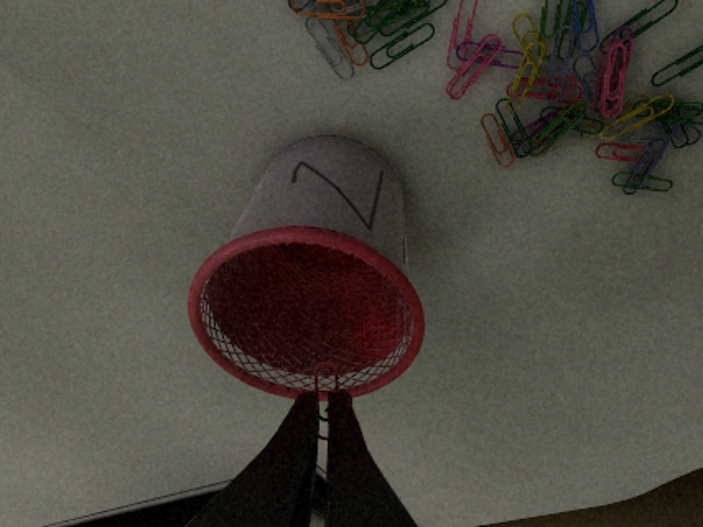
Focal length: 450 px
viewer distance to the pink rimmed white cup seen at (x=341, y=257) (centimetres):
27
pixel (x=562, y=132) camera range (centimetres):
21
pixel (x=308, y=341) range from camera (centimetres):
23
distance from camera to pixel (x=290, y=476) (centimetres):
9
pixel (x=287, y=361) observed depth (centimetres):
22
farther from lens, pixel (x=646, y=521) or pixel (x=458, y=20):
pixel (x=646, y=521)
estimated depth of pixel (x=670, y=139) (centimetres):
21
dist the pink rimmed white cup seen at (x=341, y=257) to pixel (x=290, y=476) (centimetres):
18
